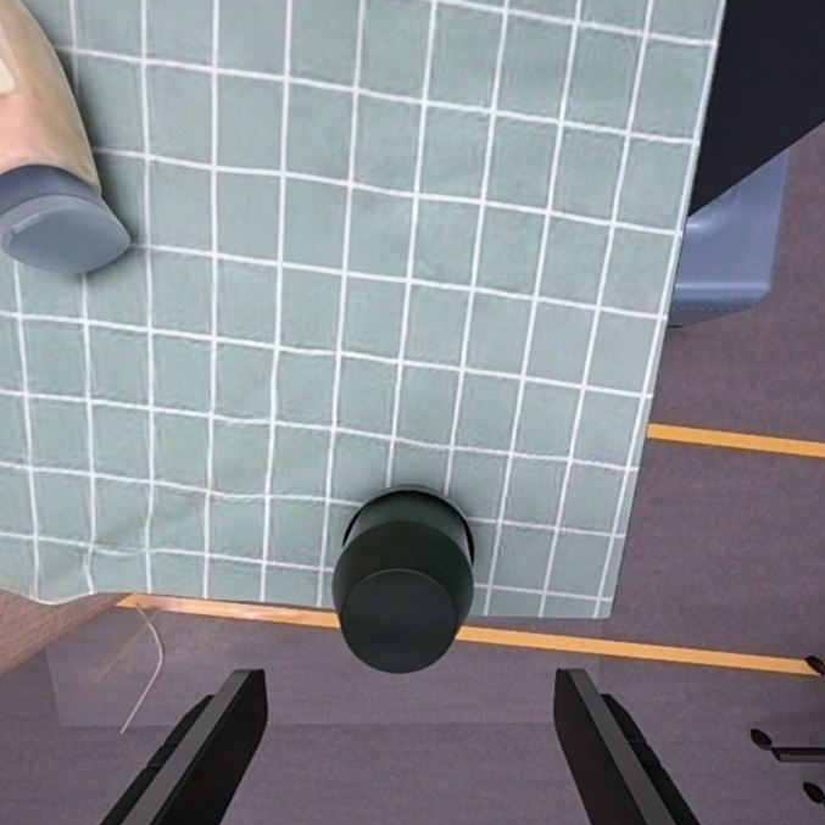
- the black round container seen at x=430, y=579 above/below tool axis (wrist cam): Up: 1.2 centimeters.
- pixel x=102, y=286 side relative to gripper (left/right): Left.
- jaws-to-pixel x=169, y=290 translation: Left: 15.1 centimeters, up: 15.1 centimeters, forward: 10.2 centimeters.
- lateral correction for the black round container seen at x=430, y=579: Right: 0.6 centimeters.
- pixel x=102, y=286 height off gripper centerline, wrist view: Up: 15.3 centimeters.
